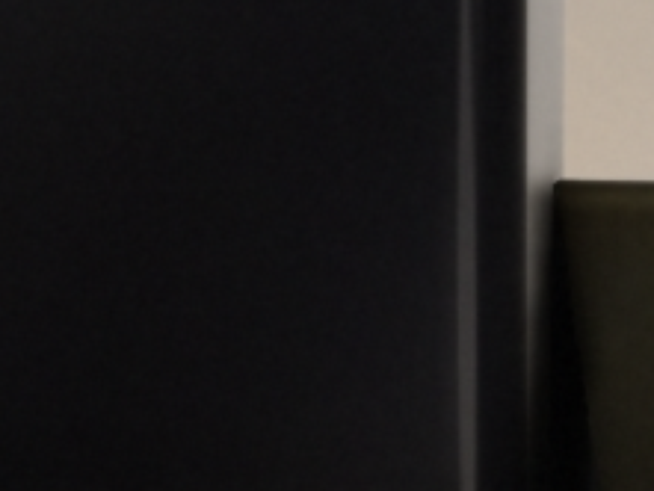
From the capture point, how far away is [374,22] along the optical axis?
0.09m

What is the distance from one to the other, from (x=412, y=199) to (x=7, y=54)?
0.02 m

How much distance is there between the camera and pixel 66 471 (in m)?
0.10

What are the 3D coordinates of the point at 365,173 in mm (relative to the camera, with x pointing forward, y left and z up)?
(92, -2, 3)

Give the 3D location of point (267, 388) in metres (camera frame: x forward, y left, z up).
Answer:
(0.095, 0.003, -0.006)

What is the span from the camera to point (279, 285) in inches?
3.70

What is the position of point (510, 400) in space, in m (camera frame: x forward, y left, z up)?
(0.095, -0.008, -0.007)

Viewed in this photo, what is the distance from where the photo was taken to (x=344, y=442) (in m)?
0.10

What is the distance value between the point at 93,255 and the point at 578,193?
2.8cm

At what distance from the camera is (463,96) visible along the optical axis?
0.298ft

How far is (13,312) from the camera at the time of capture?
9.6 cm

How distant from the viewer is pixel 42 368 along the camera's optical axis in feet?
0.32

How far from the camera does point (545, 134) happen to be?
10.6 centimetres

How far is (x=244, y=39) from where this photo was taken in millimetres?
92

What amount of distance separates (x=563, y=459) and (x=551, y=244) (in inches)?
0.45

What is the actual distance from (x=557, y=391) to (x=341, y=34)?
2.7 cm
